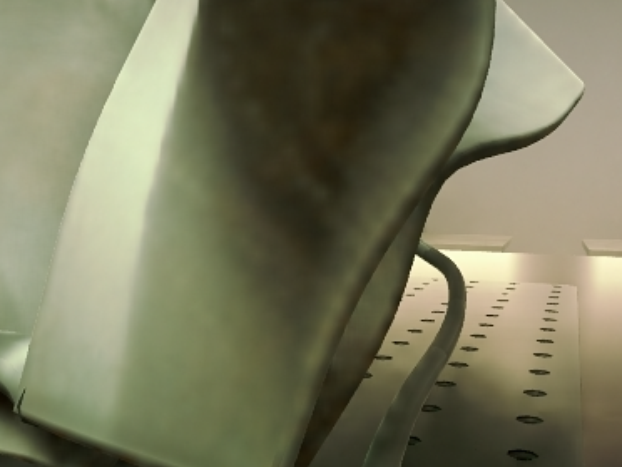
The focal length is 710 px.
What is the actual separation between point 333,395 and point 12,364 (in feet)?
0.12

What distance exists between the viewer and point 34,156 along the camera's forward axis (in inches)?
3.84

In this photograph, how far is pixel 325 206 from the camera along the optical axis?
67 millimetres

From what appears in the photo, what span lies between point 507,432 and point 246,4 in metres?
0.12

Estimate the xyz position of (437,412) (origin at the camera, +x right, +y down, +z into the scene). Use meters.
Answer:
(0.032, 0.046, 0.176)

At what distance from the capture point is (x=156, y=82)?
0.264ft

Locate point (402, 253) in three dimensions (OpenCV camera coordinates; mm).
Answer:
(12, 3, 92)

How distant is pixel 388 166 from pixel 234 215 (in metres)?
0.02

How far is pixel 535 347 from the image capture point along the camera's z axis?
25.5 centimetres

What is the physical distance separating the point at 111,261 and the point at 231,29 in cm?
3.0

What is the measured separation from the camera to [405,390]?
0.11 meters

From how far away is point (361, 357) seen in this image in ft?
0.28

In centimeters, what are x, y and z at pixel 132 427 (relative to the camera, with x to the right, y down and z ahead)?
(-1.6, 1.8, 6.5)

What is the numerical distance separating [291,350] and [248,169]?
0.064 ft

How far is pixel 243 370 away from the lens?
0.06 metres

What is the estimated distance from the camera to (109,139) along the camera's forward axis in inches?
3.10

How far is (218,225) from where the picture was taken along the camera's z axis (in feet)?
0.23
